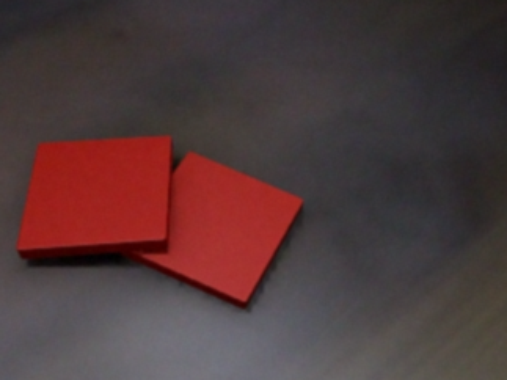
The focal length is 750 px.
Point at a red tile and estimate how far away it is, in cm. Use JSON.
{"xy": [124, 200], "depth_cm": 13.9}
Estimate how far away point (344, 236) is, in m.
0.150
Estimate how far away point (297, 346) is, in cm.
13.4
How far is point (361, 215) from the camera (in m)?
0.154
